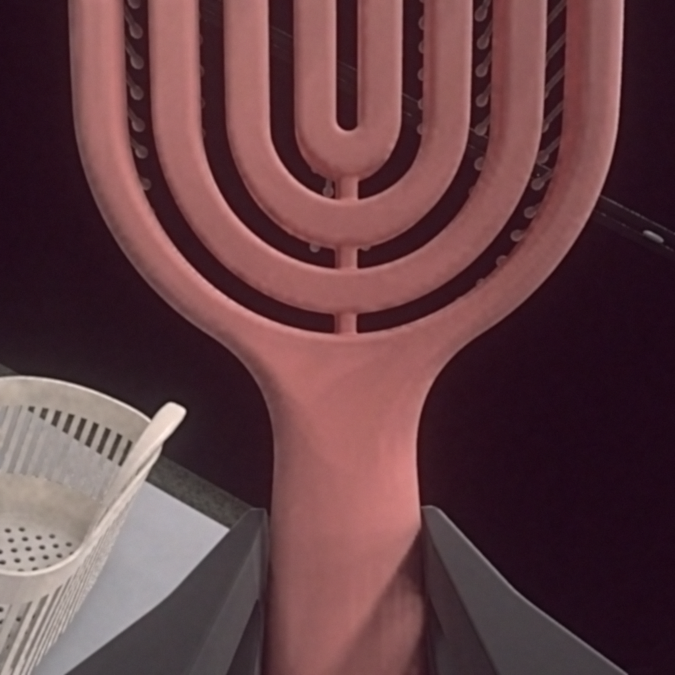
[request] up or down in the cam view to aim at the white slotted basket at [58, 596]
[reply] Down
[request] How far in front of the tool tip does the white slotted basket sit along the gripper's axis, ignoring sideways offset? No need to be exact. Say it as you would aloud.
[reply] Fourteen centimetres
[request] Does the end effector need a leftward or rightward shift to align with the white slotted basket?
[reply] Left
